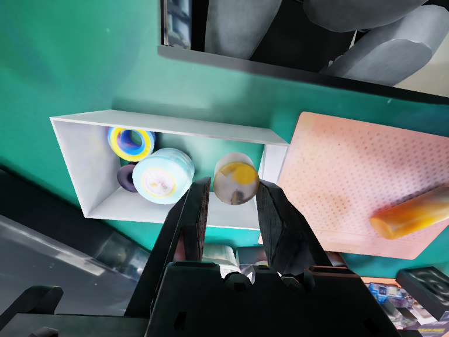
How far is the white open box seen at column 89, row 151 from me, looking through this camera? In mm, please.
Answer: Maybe 131 millimeters.
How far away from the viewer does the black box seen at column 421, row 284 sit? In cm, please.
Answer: Around 24 centimeters.
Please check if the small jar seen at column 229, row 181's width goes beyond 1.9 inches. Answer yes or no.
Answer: no
